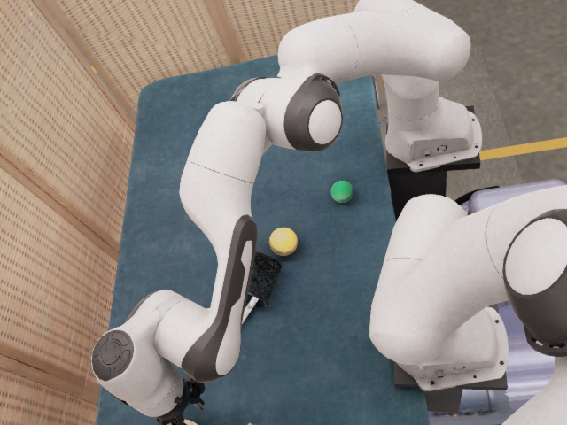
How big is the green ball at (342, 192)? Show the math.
Actual size ≈ 5.2 cm
Endpoints: (342, 180), (342, 202)
Size in pixels = 202 - 180 = 22 px
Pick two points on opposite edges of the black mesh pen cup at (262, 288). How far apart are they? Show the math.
Actual size ≈ 12.1 cm
Endpoints: (259, 307), (269, 256)
Size in pixels = √((269 - 259)² + (307 - 256)²) = 52 px
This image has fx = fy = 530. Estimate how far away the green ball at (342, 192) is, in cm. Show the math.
Depth = focal length · actual size / size in pixels = 530 · 5.2 / 22 = 125.3 cm
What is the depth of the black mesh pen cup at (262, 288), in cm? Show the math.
Depth = focal length · actual size / size in pixels = 530 · 12.1 / 52 = 123.3 cm
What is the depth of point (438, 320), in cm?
66.9
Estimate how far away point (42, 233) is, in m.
1.544
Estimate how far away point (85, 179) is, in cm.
177.4
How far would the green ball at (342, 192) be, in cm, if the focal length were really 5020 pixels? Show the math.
Depth = focal length · actual size / size in pixels = 5020 · 5.2 / 22 = 1186.5 cm
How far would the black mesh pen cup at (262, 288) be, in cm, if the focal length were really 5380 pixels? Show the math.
Depth = focal length · actual size / size in pixels = 5380 · 12.1 / 52 = 1251.9 cm
